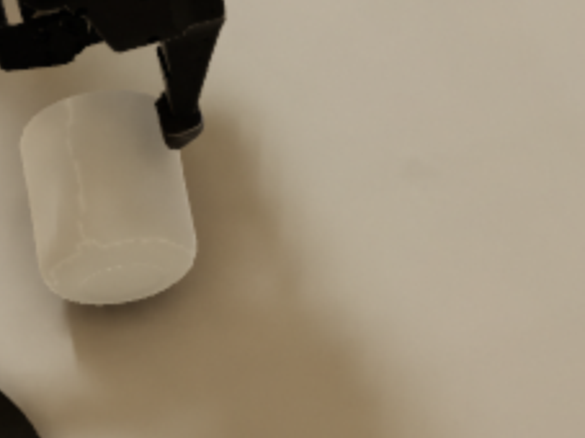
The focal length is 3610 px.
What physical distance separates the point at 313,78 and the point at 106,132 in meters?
0.116

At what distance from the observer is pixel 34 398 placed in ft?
4.138

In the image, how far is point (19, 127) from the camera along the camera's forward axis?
4.309 feet

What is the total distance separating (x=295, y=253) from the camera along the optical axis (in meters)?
1.294

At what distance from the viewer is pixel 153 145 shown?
1.248m

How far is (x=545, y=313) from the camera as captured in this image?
4.222 feet

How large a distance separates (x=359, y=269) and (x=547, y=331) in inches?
2.78

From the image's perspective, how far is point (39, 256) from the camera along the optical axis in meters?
1.250

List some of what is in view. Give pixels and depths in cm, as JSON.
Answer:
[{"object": "white cup", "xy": [135, 238], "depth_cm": 123.2}]

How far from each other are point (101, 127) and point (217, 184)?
0.078 metres

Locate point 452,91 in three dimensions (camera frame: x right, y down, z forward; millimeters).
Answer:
(59, -47, 1329)

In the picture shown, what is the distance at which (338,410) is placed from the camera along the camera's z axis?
1.264 metres

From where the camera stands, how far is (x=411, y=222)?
1.302 m

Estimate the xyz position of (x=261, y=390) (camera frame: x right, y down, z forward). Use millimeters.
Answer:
(-11, 60, 1267)
